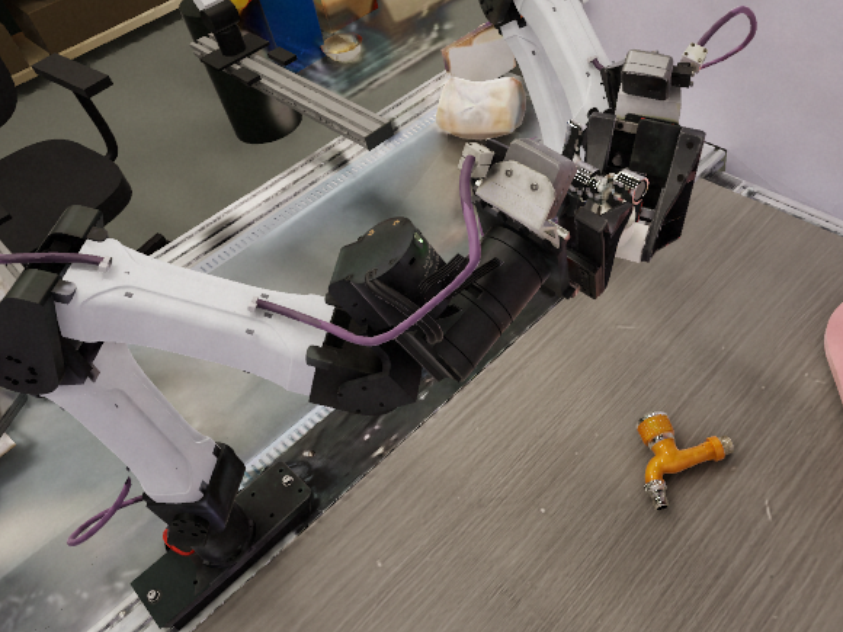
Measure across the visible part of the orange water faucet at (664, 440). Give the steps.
Actual span ≈ 7.3 cm
Edges: (643, 415), (687, 467)
Span in pixels = √((687 − 643)² + (467 − 415)²) = 68 px
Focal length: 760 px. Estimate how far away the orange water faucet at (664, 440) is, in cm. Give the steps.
Depth = focal length × actual span / span in pixels = 760 × 7.3 / 68 = 81.6 cm
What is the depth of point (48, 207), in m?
1.875
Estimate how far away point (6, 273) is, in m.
1.207
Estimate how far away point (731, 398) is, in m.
0.916
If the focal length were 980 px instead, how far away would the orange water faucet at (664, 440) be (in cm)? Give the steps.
Depth = focal length × actual span / span in pixels = 980 × 7.3 / 68 = 105.2 cm
